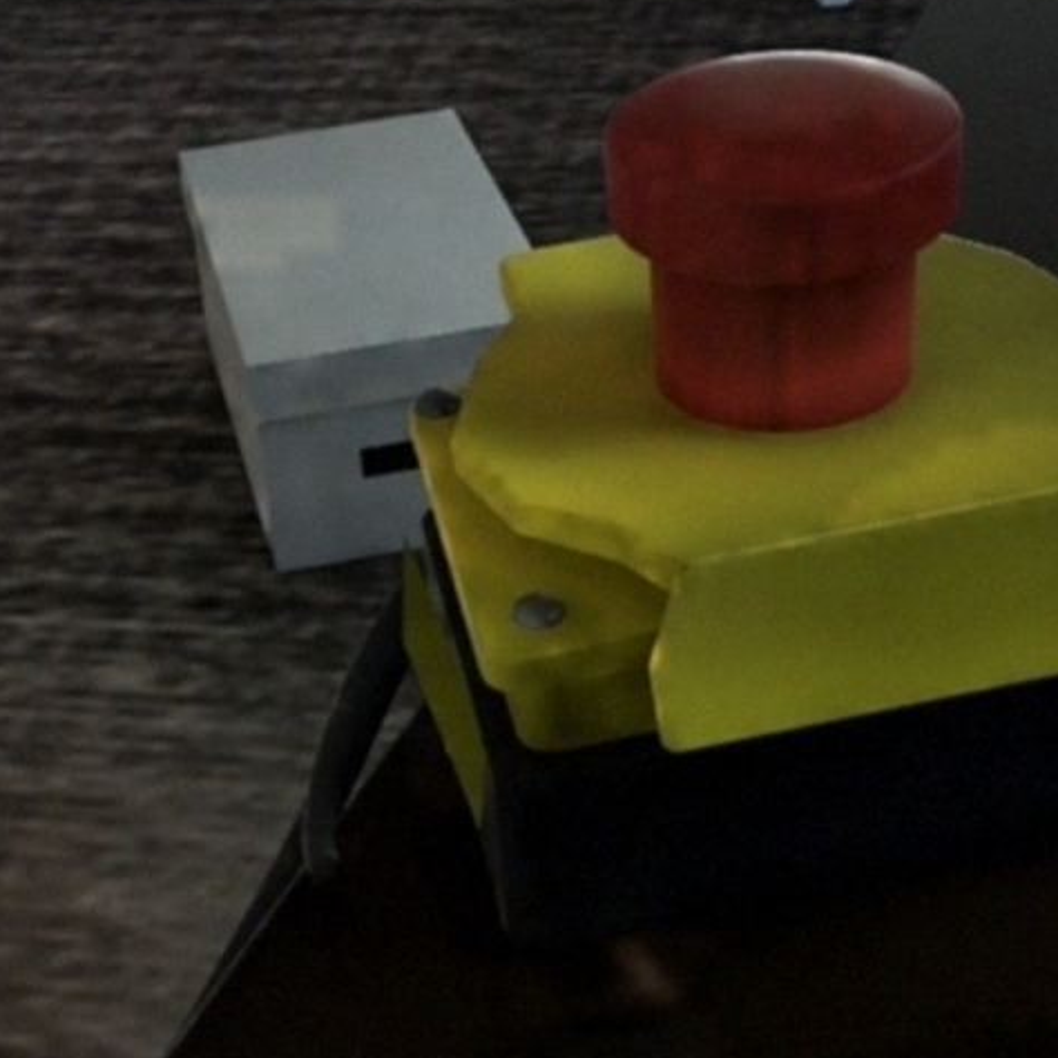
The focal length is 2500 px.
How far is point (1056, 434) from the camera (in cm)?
27.5
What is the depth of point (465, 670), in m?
0.300
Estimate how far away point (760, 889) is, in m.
0.296
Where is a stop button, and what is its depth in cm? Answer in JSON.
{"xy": [922, 516], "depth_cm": 26.4}
